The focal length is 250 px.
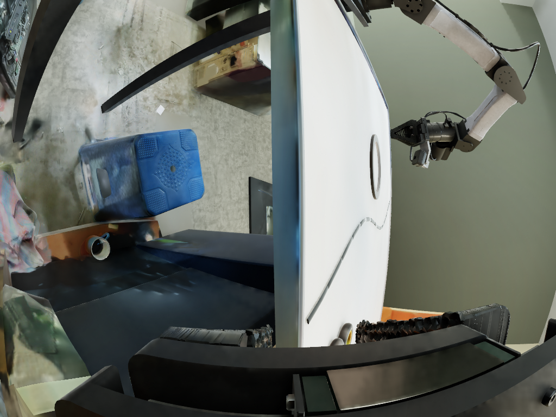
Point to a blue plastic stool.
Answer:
(160, 183)

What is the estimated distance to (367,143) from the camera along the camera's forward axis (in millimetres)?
304

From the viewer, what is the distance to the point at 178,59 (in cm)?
63.1

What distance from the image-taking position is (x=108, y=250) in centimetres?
87.0

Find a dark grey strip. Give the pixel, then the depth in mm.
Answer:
(311, 315), 147 mm

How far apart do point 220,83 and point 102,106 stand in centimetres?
69.6

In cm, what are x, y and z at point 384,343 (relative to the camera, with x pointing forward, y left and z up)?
(4.1, -2.0, -2.6)

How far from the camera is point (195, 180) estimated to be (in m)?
0.941

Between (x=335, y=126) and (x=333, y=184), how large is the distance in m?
0.044

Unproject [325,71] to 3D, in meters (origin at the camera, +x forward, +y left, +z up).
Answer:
(0.162, -0.034, 0.098)

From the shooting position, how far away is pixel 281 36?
115mm

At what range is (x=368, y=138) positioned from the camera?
1.010ft

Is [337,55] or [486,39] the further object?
[486,39]

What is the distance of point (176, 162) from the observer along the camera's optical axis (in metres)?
0.853

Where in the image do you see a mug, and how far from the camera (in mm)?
(101, 249), 901 mm

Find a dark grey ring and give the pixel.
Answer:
(375, 138)

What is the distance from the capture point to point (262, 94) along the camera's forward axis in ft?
5.144

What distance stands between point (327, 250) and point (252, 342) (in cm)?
12.6

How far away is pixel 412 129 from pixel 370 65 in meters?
0.336

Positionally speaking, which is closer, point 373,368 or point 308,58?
point 373,368

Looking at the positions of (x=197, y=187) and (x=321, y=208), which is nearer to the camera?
(x=321, y=208)
